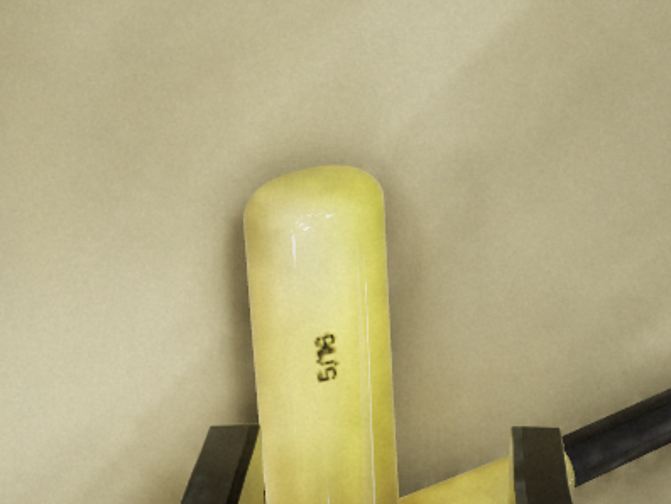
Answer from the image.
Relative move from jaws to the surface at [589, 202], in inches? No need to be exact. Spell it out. One inch right, one inch up, two inches forward.
